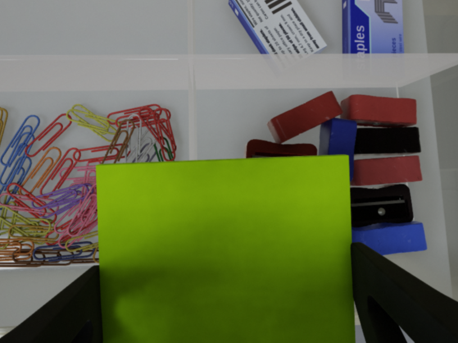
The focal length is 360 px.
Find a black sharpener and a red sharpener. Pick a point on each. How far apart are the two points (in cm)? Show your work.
Black sharpener: at (389, 202), depth ≈ 17.6 cm
Red sharpener: at (331, 106), depth ≈ 17.3 cm
Difference across the image ≈ 5.6 cm
Depth difference = 17.6 - 17.3 = 0.3 cm
Total distance = sqrt(difference across the image^2 + depth difference^2) = sqrt(5.6^2 + 0.3^2) = 5.6 cm
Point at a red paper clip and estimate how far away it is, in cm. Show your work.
Position in the image: (51, 141)
Edges: (27, 155), (61, 123)
Span in the image = sqrt((61 - 27)^2 + (155 - 123)^2) = 47 px
Actual span ≈ 2.3 cm
Distance = focal length * actual span / span in the image = 360 * 2.3 / 47 = 17.6 cm
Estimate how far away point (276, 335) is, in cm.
10.7
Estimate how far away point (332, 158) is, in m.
0.108
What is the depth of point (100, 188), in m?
0.104
